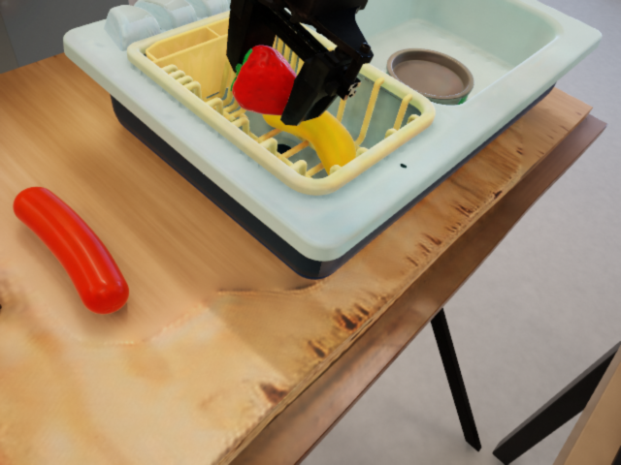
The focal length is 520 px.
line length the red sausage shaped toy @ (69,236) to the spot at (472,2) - 44.0 centimeters
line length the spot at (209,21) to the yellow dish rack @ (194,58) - 4.0 centimeters
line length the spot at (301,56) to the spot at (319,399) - 20.1 centimeters
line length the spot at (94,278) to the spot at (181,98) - 12.1 centimeters
